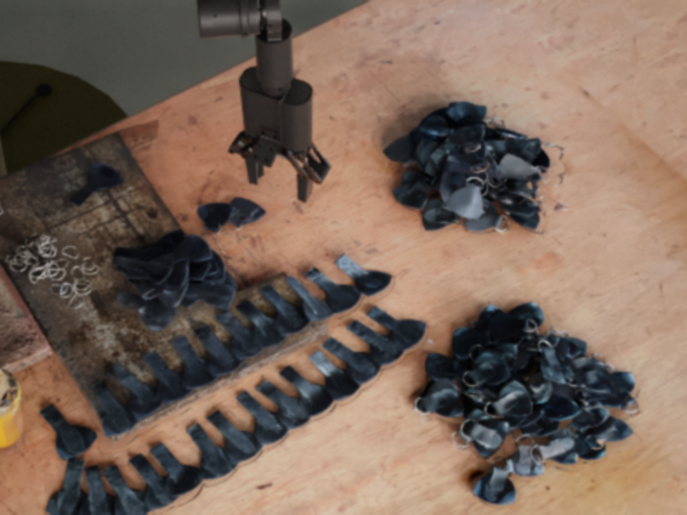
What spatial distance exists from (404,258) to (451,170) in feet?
0.48

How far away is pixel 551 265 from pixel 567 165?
7.20 inches

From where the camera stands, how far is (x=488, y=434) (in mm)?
2227

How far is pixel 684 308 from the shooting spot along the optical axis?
93.53 inches

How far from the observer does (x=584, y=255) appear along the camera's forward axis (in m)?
2.43

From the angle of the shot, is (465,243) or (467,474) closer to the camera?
(467,474)

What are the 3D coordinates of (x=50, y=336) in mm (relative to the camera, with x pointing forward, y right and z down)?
(2305, -380, 103)

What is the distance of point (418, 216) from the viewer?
2.46m

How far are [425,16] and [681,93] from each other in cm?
40.1

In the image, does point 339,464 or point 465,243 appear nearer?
point 339,464

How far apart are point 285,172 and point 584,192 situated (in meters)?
0.42

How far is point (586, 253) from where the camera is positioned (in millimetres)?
2428

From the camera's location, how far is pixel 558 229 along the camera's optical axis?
2453mm

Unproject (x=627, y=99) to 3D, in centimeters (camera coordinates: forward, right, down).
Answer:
(260.6, 41.5, -23.1)

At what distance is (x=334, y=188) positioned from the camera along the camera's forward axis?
249.0 cm

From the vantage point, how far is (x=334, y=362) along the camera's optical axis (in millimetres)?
2309
